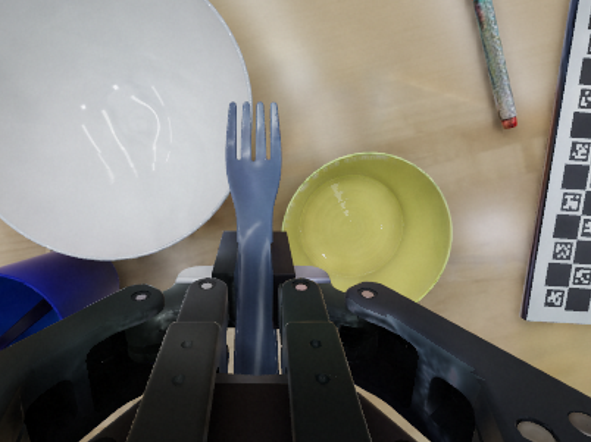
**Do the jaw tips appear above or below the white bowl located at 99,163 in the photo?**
Below

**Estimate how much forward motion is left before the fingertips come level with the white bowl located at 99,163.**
12.1 centimeters

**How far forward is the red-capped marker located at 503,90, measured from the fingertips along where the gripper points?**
13.9 centimeters

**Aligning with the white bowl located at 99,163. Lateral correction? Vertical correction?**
Left by 11.9 centimeters / up by 1.5 centimeters

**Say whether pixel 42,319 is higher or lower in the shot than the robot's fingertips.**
Lower

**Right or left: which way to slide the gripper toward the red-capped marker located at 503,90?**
Right

